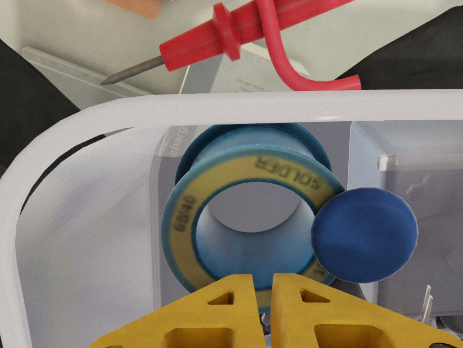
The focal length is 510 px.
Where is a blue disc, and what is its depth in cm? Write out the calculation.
Pixel: (348, 244)
Edges: (310, 235), (417, 235)
Apparent size = 417 - 310 = 107 px
True size ≈ 2.0 cm
Depth = focal length * true size / apparent size = 510 * 2.0 / 107 = 9.5 cm
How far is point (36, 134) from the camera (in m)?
0.12
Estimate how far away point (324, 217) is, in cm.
9.9
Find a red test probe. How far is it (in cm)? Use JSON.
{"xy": [301, 7], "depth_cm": 10.5}
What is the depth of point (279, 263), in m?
0.12
